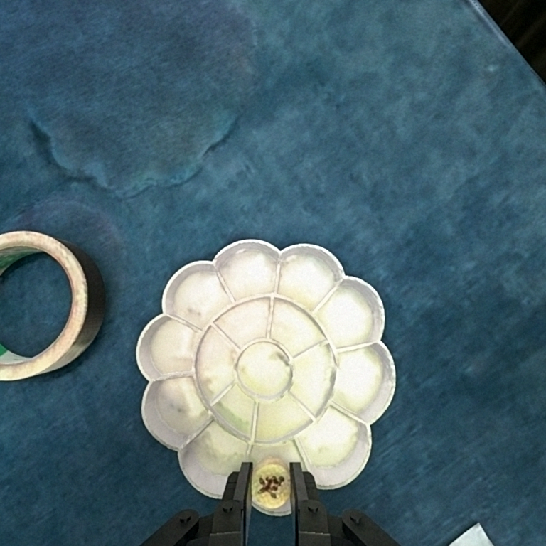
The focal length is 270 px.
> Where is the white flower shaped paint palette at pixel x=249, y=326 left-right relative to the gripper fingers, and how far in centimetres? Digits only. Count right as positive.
-1.5
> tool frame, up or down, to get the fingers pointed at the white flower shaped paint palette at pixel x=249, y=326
up
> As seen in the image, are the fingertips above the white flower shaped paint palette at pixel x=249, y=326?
no
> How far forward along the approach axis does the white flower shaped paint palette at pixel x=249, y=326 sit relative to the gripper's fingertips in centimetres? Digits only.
2.0
